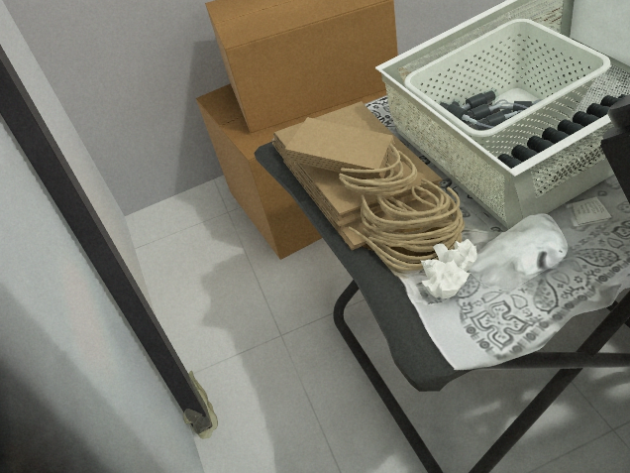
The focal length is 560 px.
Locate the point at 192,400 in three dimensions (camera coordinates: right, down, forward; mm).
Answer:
(-203, 271, 921)

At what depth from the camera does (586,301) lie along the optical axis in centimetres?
55.7

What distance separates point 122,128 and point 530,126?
0.947m

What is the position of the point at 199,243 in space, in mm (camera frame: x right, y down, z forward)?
(-274, 16, 1320)

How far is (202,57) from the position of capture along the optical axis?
1.283 metres

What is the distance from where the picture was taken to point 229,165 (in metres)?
1.253

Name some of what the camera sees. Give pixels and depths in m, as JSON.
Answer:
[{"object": "crumpled white tissue", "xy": [447, 286], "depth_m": 0.574}, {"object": "small square packet", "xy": [586, 211], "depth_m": 0.650}, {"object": "white mesh tray", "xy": [580, 18], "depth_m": 0.846}]

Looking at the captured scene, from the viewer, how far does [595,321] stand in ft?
3.237

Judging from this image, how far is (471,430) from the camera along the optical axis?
0.888 meters

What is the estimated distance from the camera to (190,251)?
1.306m

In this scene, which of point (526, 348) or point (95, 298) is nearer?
point (526, 348)

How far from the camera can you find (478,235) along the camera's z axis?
2.180 feet

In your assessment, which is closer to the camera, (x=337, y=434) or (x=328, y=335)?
(x=337, y=434)

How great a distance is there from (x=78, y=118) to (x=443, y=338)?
1.025 m

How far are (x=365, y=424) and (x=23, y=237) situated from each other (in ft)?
2.039

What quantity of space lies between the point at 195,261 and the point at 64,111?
0.434 m

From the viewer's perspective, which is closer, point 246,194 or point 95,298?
point 95,298

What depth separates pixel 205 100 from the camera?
122.8 centimetres
